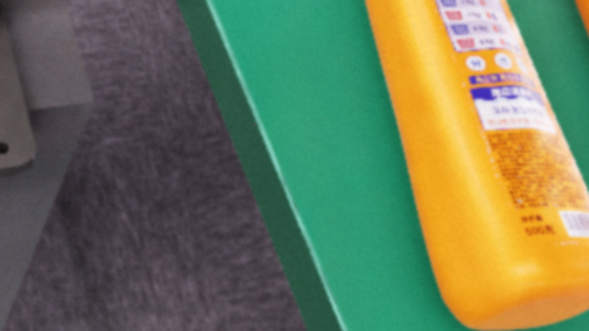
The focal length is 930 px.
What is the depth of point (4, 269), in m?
0.615
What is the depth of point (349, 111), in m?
0.519
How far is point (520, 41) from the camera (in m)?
0.520
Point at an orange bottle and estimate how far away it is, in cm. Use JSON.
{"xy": [481, 234], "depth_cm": 43.3}
